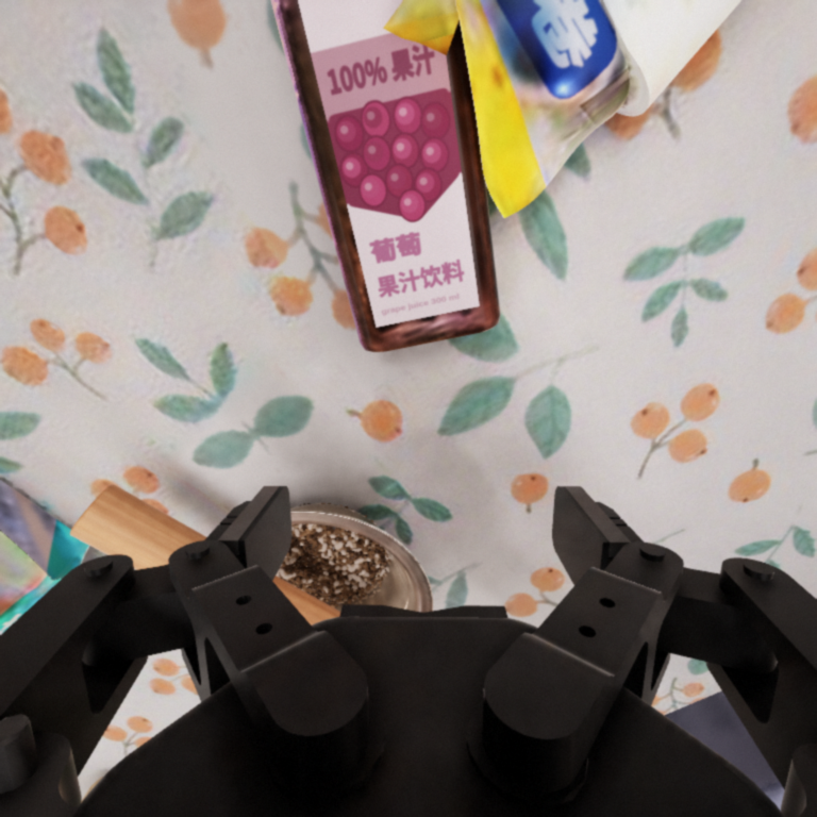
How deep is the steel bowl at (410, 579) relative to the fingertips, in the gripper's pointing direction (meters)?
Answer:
Around 0.079 meters
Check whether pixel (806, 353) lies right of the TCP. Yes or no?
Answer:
Yes
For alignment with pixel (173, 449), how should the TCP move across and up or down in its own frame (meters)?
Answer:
Left 0.141 meters, down 0.014 meters
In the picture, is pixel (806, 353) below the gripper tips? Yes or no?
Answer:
No
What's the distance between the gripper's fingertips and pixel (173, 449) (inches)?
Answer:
Around 6.8 inches
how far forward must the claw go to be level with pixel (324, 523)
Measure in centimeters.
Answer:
Around 6.6 centimeters
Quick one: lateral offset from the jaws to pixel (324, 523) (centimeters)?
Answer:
Left 4.8 centimeters
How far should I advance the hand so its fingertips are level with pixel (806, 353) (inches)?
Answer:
Around 4.0 inches
